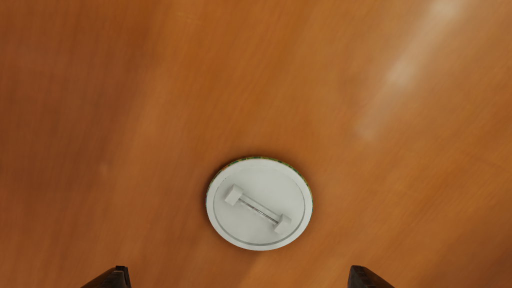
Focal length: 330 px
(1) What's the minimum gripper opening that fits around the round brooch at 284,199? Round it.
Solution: 0.04 metres
